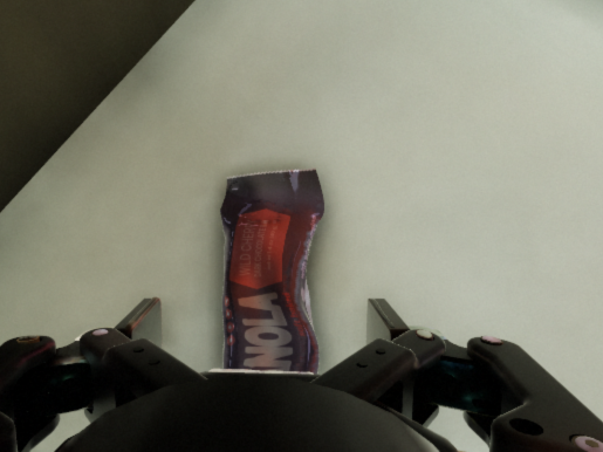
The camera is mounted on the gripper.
Question: Compute the left/right, up/down and forward/back components of the move to the purple snack bar, in the hand frame. [mm] Tell me briefly.
Answer: Approximately 5 mm left, 8 mm up and 10 mm forward.

Question: Lateral offset direction of the surface at <560, 107> relative to the TCP: left or right? Tell me briefly.
Answer: Right, I think.

Question: Find the offset of the surface at <84, 145> from the fingertip point, expressed in the gripper frame. [mm] Tell me briefly.
Answer: Go 109 mm left, 77 mm up and 71 mm forward.

Question: From the camera, how far is the surface at <560, 107>, in mm? Tell me briefly.
Answer: The camera is 265 mm from the surface at <560, 107>.

Question: How far is it from the fingertips to the surface at <180, 121>, in mm? Tell me briefly.
Answer: Close to 134 mm.

Question: What vertical offset, in the gripper frame, lies between the surface at <560, 107> and the gripper's approach axis, in mm? Tell me briefly.
Answer: Looks like 101 mm up.

